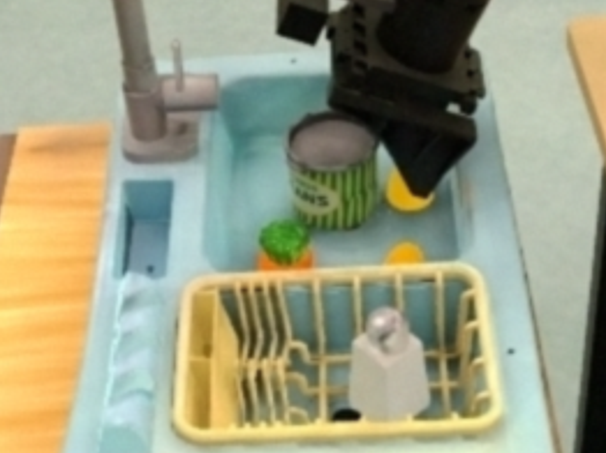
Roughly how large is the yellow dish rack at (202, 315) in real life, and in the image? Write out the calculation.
Physical span ≈ 18.4 cm
Opposite edges: (175, 362), (494, 346)
Apparent span = √((494 − 175)² + (362 − 346)²) = 319 px
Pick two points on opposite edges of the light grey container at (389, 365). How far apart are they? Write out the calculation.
Physical span ≈ 4.3 cm
Opposite edges: (352, 365), (425, 365)
Apparent span = 425 − 352 = 73 px
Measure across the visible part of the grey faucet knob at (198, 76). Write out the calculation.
Physical span ≈ 3.8 cm
Opposite edges: (162, 76), (219, 76)
Apparent span = 219 − 162 = 57 px
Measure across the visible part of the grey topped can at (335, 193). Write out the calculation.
Physical span ≈ 6.1 cm
Opposite edges: (291, 200), (378, 188)
Apparent span = √((378 − 291)² + (200 − 188)²) = 88 px
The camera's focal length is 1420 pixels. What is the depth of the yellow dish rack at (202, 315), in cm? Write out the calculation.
Distance = focal length × physical span / apparent span = 1420 × 18.4 / 319 = 81.9 cm
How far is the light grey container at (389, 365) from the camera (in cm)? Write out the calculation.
Distance = focal length × physical span / apparent span = 1420 × 4.3 / 73 = 83.6 cm
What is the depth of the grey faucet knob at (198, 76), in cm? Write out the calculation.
Distance = focal length × physical span / apparent span = 1420 × 3.8 / 57 = 94.7 cm
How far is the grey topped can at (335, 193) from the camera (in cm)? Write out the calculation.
Distance = focal length × physical span / apparent span = 1420 × 6.1 / 88 = 98.4 cm
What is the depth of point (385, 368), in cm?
80.8
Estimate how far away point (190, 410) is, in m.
0.81
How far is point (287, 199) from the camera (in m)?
1.01
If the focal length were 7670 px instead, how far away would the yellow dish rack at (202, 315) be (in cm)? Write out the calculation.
Distance = focal length × physical span / apparent span = 7670 × 18.4 / 319 = 442.4 cm
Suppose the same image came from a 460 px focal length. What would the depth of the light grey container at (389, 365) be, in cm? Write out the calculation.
Distance = focal length × physical span / apparent span = 460 × 4.3 / 73 = 27.1 cm
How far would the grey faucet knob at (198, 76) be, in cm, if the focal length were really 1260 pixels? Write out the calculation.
Distance = focal length × physical span / apparent span = 1260 × 3.8 / 57 = 84.0 cm
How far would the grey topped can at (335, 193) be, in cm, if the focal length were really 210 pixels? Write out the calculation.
Distance = focal length × physical span / apparent span = 210 × 6.1 / 88 = 14.6 cm
